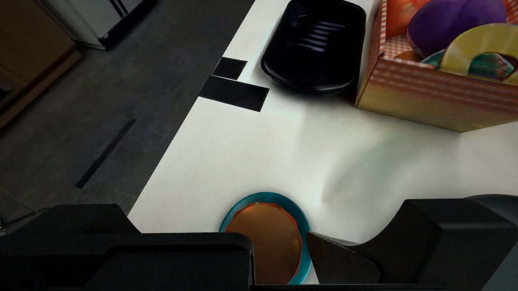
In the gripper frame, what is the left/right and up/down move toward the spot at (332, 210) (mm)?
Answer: Right 81 mm; down 21 mm
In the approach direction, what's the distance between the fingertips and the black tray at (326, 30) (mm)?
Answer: Approx. 307 mm
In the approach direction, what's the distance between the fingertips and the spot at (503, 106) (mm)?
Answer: Approx. 78 mm
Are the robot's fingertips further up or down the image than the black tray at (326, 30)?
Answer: Down
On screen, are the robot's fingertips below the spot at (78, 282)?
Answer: No
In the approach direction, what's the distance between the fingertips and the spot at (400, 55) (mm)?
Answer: Approx. 174 mm
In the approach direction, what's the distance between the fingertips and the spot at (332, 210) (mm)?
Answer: Approx. 52 mm
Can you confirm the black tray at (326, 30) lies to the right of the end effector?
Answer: Yes
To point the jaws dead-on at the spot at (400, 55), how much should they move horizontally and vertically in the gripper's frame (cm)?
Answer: Right 19.7 cm; up 15.0 cm
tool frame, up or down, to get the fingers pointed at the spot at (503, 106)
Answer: Up
